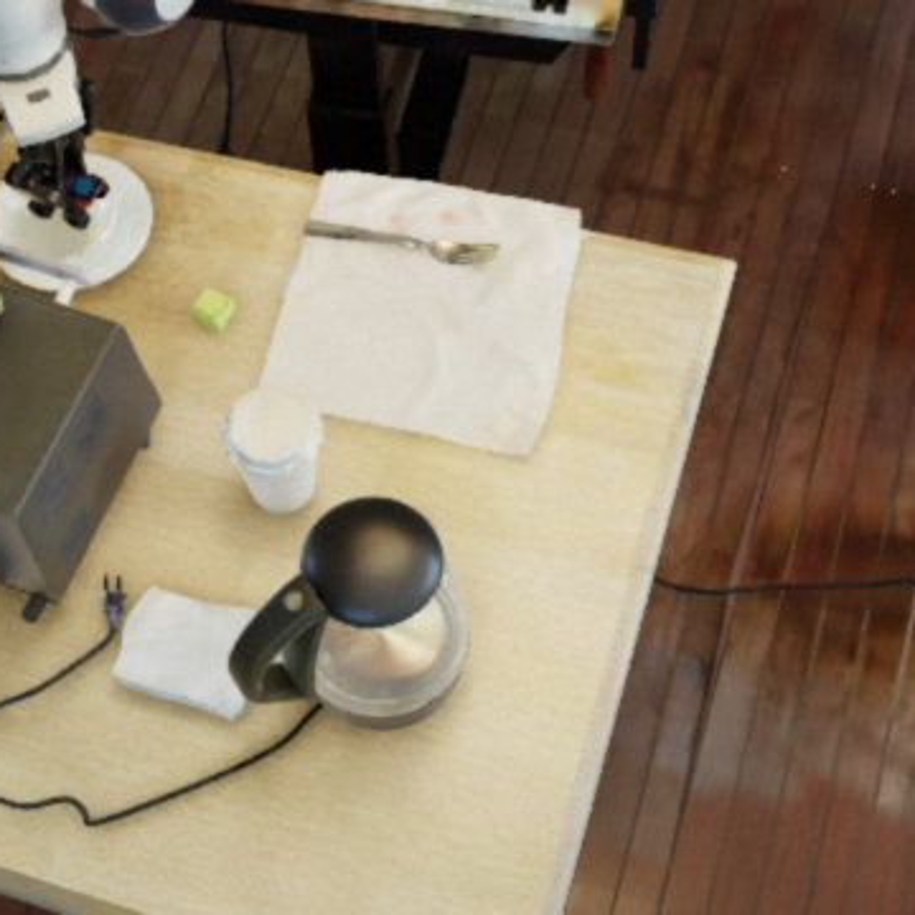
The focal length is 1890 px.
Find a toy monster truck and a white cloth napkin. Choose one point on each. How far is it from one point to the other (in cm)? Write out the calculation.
Toy monster truck: pixel (74, 214), depth: about 184.6 cm
White cloth napkin: pixel (407, 346), depth: about 184.0 cm
Difference across the image: about 34.9 cm
Depth difference = 184.6 - 184.0 = 0.6 cm
Total distance = sqrt(difference across the image^2 + depth difference^2) = sqrt(34.9^2 + 0.6^2) = 34.9 cm
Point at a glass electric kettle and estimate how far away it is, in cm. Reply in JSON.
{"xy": [390, 568], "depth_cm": 149.1}
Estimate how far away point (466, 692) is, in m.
1.667
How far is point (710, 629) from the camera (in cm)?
261.8
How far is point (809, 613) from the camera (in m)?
2.609
